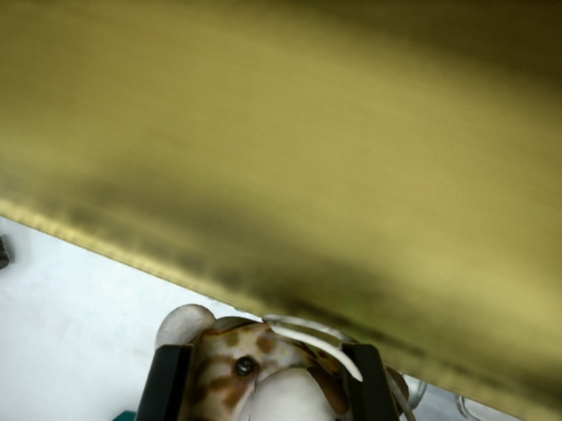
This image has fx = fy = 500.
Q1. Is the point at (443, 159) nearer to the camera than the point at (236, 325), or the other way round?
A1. That's the point at (236, 325).

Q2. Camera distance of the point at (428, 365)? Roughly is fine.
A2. It's about 14 centimetres away.

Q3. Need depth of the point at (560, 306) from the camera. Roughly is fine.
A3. The depth is 14 centimetres.

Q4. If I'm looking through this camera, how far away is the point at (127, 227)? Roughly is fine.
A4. Its depth is about 15 centimetres.

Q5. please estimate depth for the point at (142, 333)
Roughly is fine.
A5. The depth is 88 centimetres.

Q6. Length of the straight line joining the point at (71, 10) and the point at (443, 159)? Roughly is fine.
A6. Around 13 centimetres, point to point.

